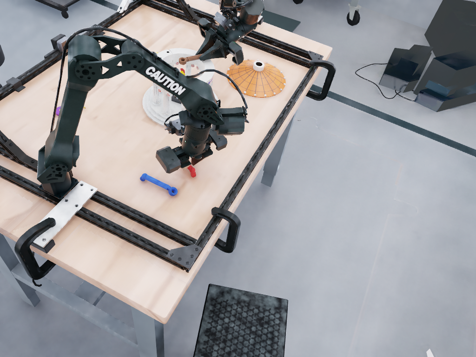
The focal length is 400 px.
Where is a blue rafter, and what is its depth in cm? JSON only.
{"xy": [170, 188], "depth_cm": 102.4}
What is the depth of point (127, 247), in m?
0.923
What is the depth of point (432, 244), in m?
2.081
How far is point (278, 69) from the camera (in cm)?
143.4
